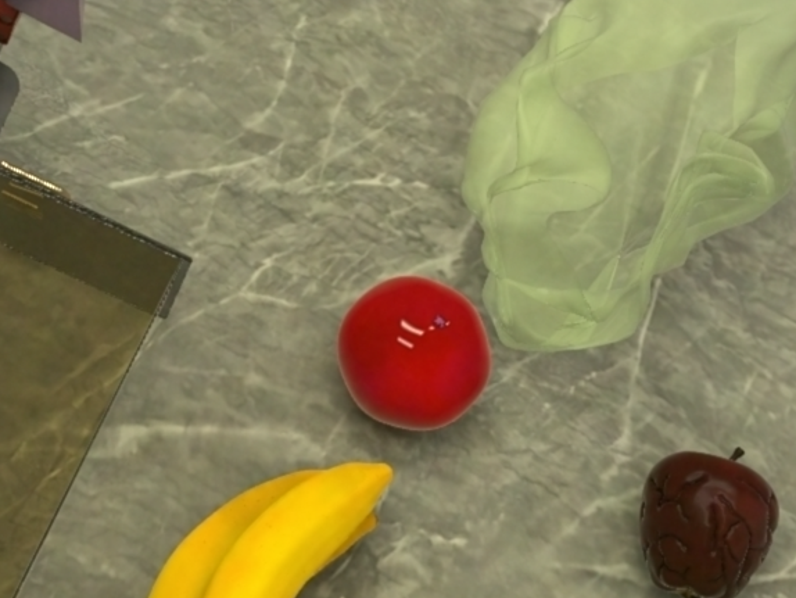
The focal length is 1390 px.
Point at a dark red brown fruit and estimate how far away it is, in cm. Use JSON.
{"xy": [719, 508], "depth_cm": 63.9}
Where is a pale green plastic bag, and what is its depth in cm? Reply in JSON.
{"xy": [712, 135], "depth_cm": 60.3}
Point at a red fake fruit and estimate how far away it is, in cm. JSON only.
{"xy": [423, 375], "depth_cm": 62.3}
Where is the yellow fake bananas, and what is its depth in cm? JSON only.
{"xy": [301, 523], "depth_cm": 55.7}
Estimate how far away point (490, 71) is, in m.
0.799
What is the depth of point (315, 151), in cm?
73.6
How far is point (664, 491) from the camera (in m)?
0.654
